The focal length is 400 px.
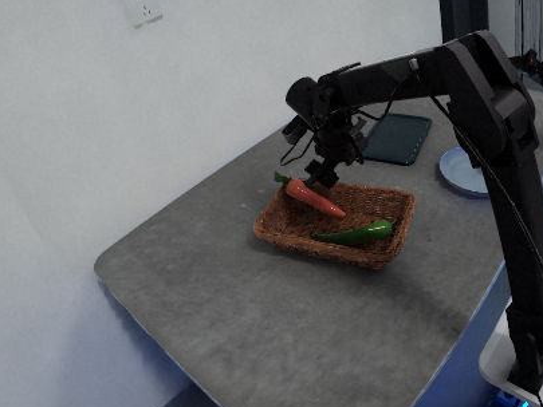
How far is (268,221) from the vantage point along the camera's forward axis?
0.80 metres

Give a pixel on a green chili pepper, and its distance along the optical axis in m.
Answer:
[382,229], 0.722 m

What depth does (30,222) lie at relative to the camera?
76.2cm

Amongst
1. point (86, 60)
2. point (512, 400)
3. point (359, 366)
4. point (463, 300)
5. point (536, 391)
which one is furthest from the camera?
point (512, 400)

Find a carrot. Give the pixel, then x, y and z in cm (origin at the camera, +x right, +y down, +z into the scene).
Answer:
[300, 192], at (6.1, -2.4, 82.5)

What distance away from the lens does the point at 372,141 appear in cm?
105.4

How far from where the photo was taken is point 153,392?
1187 millimetres

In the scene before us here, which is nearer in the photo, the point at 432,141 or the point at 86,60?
the point at 86,60

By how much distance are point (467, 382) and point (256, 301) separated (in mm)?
955

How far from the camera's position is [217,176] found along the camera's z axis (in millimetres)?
1082

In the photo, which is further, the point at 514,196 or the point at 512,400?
the point at 512,400

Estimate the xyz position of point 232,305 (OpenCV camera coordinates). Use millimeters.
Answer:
(-70, 186, 701)

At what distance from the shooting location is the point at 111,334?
100.5cm

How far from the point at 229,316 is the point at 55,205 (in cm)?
47.1

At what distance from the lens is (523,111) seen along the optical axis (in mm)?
339

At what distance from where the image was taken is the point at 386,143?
1.03m

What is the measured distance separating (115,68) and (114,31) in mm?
87

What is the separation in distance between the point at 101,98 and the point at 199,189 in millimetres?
363

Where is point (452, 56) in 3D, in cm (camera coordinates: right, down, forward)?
(16.8, -13.7, 32.6)
